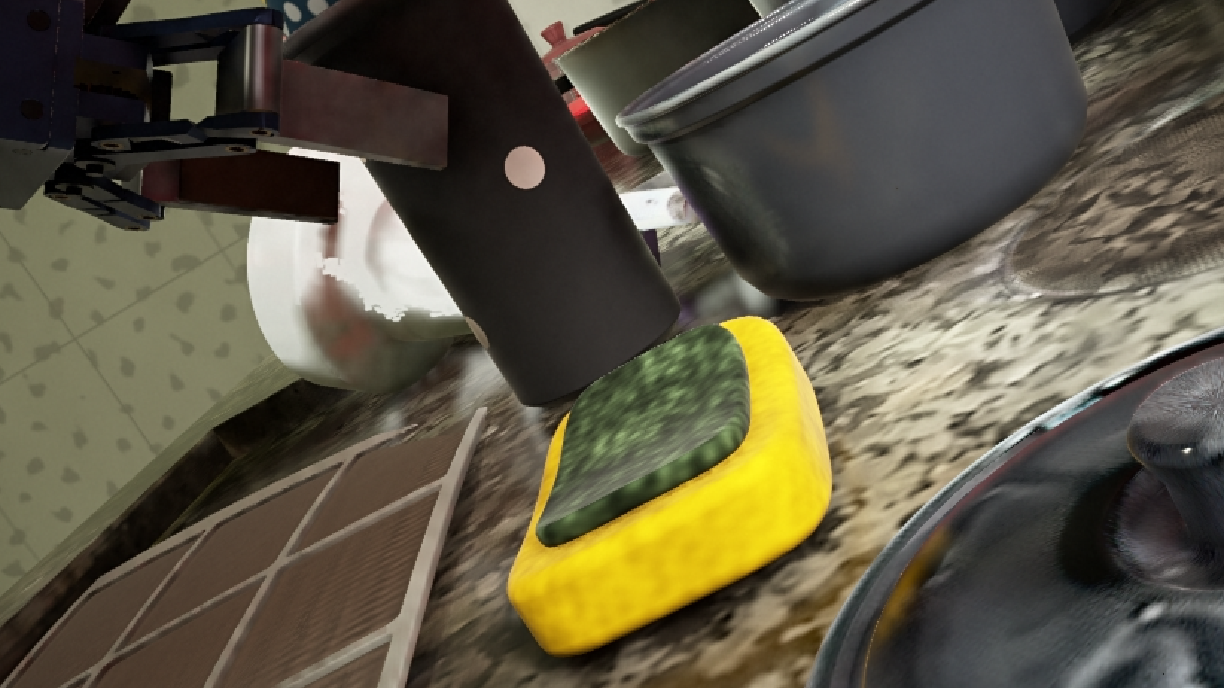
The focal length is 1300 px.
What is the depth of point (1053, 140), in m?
0.35
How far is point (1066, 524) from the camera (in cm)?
17.1
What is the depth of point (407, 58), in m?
0.39
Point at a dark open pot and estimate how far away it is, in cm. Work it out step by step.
Location: (916, 148)
Edges: (702, 221), (1060, 17)
Apparent size = sqrt((1060 - 702)^2 + (221 - 17)^2) = 412 px
Actual size: about 11.4 cm
Depth = focal length * actual size / apparent size = 1300 * 11.4 / 412 = 36.0 cm
